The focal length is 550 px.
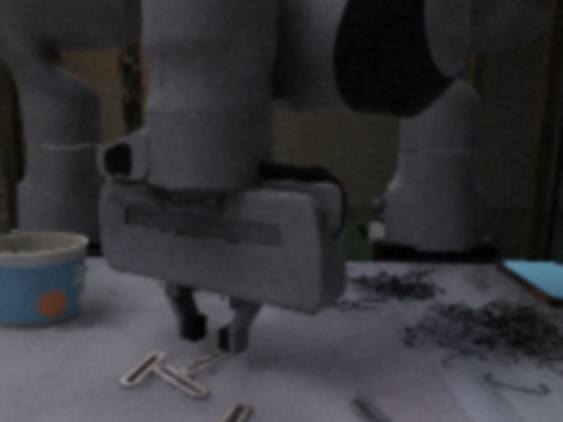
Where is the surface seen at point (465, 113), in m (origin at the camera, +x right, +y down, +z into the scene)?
(0.250, -0.131, 0.788)

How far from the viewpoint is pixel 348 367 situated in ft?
1.337

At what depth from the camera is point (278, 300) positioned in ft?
1.140

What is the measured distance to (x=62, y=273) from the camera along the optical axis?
1.528 ft

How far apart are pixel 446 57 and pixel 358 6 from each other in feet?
0.202

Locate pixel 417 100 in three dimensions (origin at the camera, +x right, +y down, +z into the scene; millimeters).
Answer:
(84, -69, 361)

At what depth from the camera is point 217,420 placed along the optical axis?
1.060ft

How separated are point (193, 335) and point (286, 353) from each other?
0.077 meters

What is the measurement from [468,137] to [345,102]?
46.8cm

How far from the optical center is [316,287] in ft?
1.090

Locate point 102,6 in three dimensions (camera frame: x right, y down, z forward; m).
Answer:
(-0.245, -0.273, 0.752)

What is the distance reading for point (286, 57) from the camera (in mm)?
385

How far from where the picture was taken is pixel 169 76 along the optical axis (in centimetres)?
34.4

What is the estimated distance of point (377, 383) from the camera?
382mm

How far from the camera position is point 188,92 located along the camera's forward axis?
0.339 m

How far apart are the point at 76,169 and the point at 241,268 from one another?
0.512 metres
